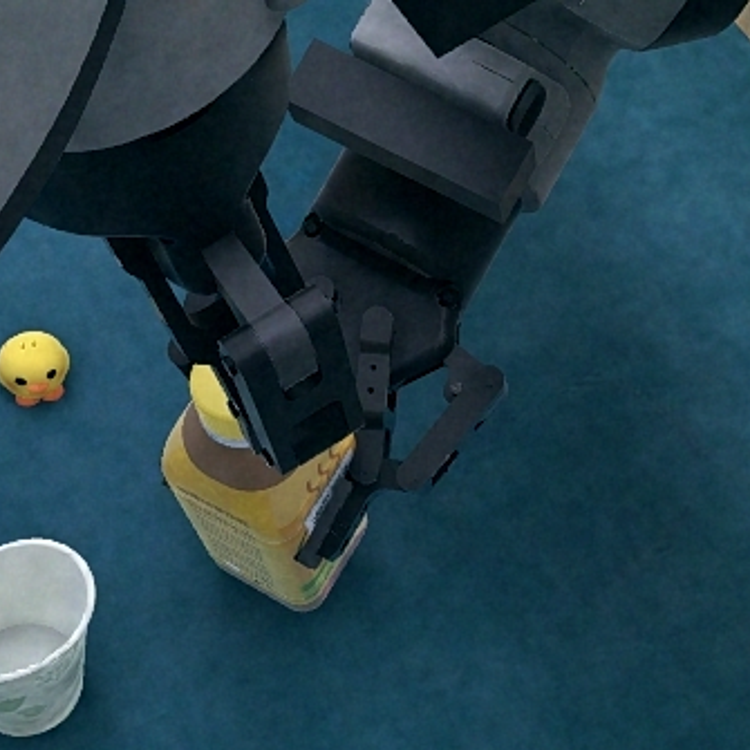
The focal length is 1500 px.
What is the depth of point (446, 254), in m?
0.58
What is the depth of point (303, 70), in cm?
54.3
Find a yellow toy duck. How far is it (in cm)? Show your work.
Position in the image: (25, 359)
Opposite edges: (32, 331), (32, 405)
Size in pixels = 405 - 331 = 74 px
Actual size ≈ 3.7 cm
Depth = focal length * actual size / size in pixels = 1500 * 3.7 / 74 = 75.0 cm
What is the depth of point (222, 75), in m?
0.27
